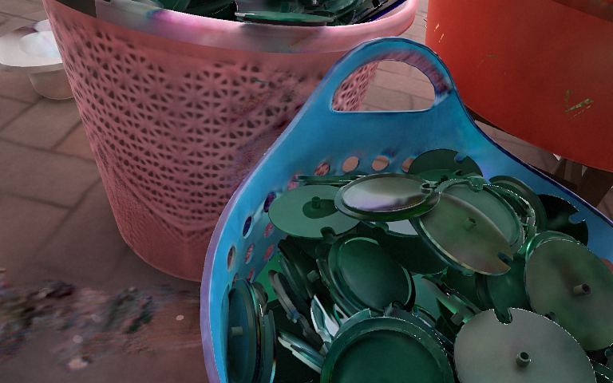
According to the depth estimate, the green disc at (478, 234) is thirty-one centimetres from the camera.
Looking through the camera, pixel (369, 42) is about thirty-seven centimetres away.
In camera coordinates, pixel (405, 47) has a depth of thirty-nine centimetres.
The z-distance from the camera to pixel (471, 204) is thirty-five centimetres.
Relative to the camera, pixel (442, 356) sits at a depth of twenty-five centimetres.
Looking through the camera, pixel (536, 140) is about fifty-seven centimetres away.
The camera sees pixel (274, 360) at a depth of twenty-eight centimetres.
